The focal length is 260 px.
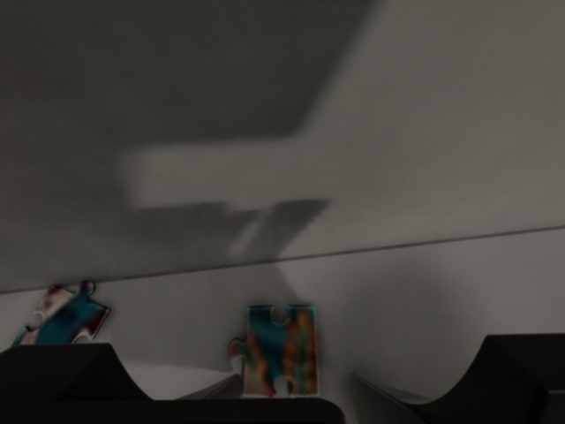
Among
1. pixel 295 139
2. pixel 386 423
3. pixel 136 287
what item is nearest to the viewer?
pixel 295 139

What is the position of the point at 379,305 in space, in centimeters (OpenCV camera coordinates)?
(6.1, 5.9, 16.6)

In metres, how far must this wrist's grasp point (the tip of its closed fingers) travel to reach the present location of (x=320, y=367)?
0.020

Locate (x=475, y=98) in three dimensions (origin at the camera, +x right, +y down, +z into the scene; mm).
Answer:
(46, -27, 63)

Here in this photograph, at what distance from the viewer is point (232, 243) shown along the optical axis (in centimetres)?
14.0

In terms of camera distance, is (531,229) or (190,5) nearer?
(190,5)

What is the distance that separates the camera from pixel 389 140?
0.074 m

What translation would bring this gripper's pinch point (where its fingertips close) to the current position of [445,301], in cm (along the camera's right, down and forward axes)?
(9.6, -3.3, 2.6)

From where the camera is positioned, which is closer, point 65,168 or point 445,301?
point 65,168

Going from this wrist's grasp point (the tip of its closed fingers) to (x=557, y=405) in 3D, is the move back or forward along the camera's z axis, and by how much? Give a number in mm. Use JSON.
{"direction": "back", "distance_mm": 103}

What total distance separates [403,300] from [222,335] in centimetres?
11.4

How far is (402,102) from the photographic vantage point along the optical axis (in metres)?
0.061

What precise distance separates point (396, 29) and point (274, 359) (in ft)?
0.527

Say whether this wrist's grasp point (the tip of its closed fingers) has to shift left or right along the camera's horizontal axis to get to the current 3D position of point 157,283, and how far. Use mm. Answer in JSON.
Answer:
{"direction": "left", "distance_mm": 89}

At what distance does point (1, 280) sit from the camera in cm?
15.4

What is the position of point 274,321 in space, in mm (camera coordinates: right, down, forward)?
(-5, 67, 162)

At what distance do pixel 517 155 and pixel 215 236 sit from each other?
0.122 metres

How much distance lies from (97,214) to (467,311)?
20.2 cm

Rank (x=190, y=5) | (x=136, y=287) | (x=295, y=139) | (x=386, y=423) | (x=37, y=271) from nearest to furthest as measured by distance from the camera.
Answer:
(x=190, y=5) → (x=295, y=139) → (x=386, y=423) → (x=37, y=271) → (x=136, y=287)

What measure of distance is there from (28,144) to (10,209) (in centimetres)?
4.1

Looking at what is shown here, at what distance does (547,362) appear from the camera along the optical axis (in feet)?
0.131

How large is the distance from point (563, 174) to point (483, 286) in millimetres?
90

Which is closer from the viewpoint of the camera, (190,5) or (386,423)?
(190,5)

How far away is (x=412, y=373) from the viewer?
5.95 inches

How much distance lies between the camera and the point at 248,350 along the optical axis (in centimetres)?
15.6

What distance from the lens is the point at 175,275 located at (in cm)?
17.7

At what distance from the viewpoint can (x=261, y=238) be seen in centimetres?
13.7
